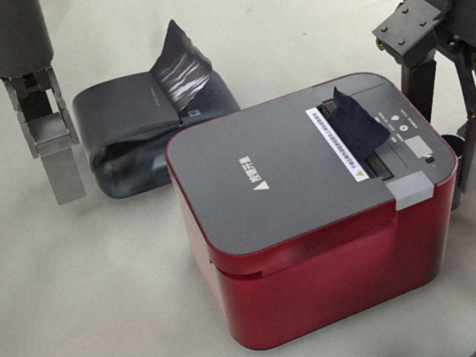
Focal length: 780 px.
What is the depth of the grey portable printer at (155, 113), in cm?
58.6
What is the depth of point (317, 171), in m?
0.474
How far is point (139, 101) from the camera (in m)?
0.601
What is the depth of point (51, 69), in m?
0.501
